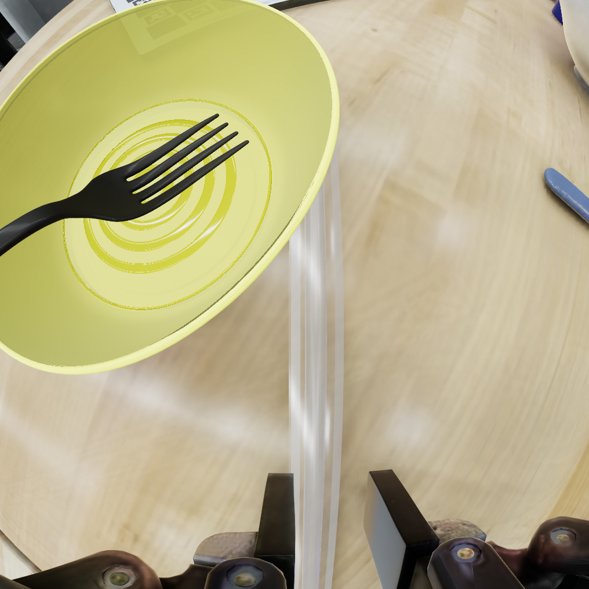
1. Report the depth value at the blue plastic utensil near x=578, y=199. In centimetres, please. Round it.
10 centimeters
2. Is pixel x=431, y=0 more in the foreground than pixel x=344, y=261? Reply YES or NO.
NO
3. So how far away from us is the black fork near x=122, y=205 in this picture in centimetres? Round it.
8 centimeters
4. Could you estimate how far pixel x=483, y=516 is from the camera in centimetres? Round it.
8 centimeters
